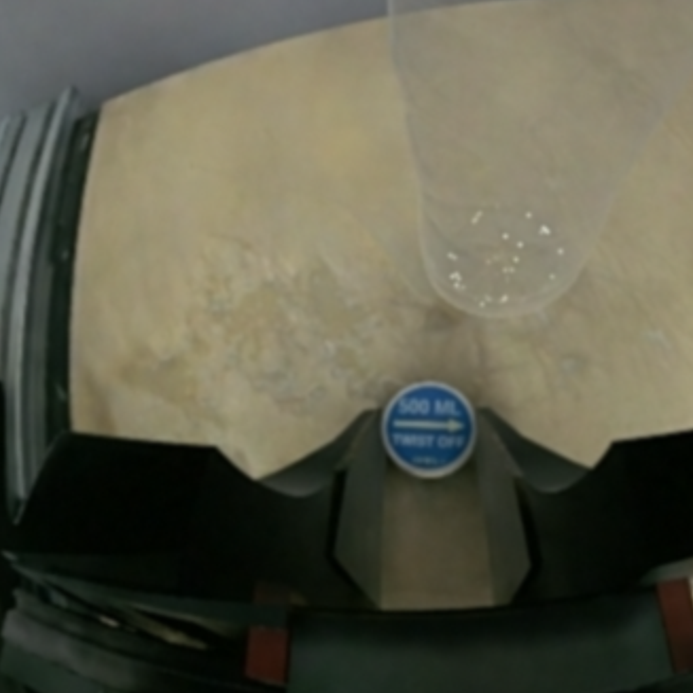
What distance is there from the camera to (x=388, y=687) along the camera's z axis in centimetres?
2.8

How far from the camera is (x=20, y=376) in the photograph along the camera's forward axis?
0.200m

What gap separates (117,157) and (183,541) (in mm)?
250

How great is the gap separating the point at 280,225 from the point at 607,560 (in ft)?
0.585

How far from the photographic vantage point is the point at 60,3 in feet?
0.665

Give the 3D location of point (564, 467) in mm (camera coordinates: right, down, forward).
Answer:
(40, 24, 81)

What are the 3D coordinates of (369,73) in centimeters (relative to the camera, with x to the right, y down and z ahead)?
(0.8, -13.6, 21.2)

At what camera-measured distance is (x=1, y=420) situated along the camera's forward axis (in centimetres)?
19.6

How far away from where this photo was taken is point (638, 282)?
0.517 feet

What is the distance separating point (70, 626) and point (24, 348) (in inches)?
8.49

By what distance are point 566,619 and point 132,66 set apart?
0.351 metres

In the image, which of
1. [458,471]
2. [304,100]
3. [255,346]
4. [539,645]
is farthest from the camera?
[304,100]

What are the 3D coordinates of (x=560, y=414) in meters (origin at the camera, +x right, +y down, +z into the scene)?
(0.072, 0.025, 0.151)

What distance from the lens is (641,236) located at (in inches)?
6.39

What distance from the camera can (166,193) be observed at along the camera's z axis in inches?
8.33

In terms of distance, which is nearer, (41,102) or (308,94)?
(308,94)

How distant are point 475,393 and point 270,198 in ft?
0.387

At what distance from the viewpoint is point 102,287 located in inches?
7.99

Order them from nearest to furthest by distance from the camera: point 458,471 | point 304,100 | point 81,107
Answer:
1. point 458,471
2. point 304,100
3. point 81,107

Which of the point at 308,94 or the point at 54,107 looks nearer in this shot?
the point at 308,94

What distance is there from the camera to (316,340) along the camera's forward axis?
17.6cm

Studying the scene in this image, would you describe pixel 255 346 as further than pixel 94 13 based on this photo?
No

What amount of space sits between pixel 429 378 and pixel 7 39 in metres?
0.327
